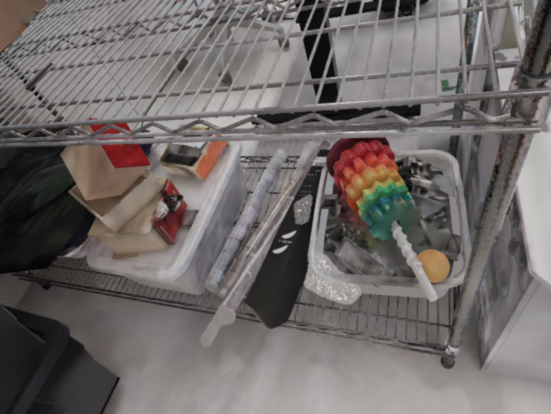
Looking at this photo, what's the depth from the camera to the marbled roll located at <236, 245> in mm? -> roughly 927 mm
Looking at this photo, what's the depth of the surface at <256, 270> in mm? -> roughly 872 mm
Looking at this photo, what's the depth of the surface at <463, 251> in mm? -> roughly 666 mm
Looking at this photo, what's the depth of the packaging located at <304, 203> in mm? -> roughly 831 mm
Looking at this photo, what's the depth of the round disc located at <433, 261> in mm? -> roughly 628 mm
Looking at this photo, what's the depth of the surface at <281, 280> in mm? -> roughly 752 mm
